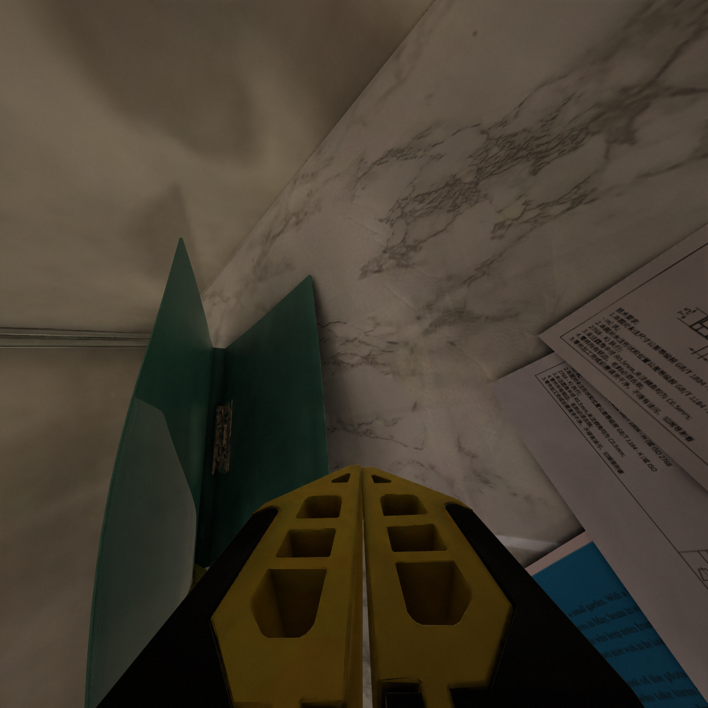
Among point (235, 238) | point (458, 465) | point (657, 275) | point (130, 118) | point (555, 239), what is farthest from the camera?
point (235, 238)

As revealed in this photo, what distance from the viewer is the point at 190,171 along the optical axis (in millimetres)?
254

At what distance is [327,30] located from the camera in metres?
0.183

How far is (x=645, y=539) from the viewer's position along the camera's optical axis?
12.0 centimetres

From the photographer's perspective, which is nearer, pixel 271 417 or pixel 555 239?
pixel 555 239

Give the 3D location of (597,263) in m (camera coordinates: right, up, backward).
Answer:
(0.143, 0.053, -0.131)

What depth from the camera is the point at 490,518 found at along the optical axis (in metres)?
0.167

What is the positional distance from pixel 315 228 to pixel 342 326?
12.7 cm

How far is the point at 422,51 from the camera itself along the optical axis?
189 mm

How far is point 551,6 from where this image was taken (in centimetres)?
14.1

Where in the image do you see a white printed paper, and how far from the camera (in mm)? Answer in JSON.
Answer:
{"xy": [657, 520], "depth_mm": 117}

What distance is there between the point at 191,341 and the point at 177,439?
0.105 meters

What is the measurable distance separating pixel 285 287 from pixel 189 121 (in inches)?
6.77

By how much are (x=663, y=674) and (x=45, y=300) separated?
0.783 m

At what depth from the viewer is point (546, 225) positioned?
0.474 ft

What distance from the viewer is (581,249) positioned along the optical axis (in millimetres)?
135

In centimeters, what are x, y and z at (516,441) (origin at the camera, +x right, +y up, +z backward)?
(11.4, -6.1, -15.7)

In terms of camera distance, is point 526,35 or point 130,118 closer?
point 526,35
